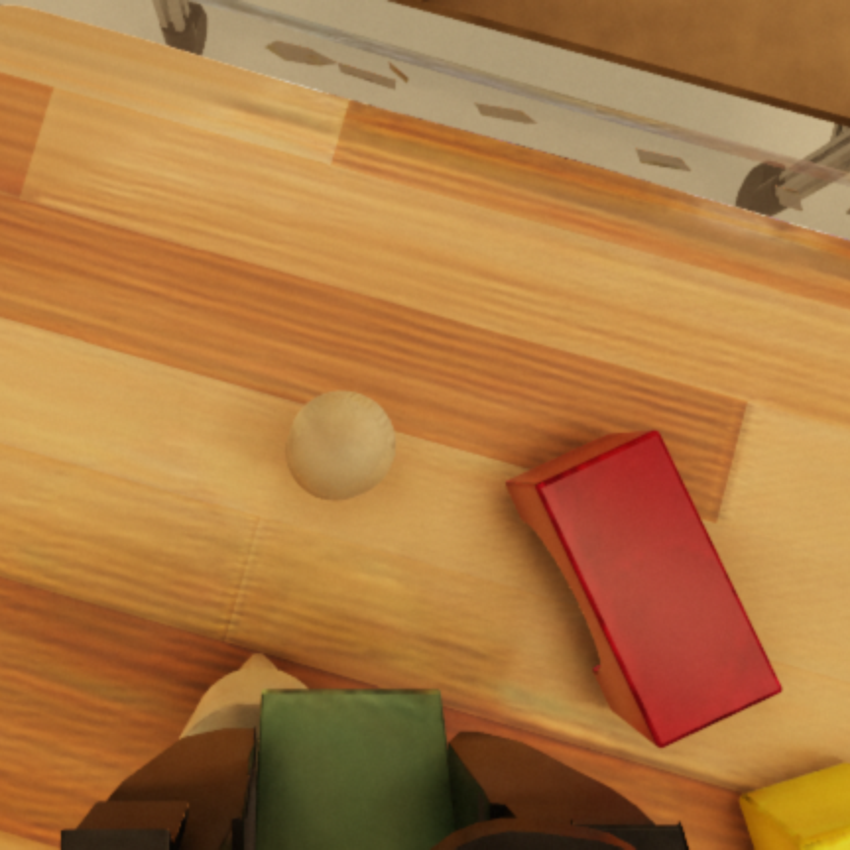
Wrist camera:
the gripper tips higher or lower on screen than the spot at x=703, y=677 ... lower
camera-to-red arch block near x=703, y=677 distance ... 17.5 cm
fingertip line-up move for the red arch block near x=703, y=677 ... 7.5 cm to the right, then 0.8 cm up
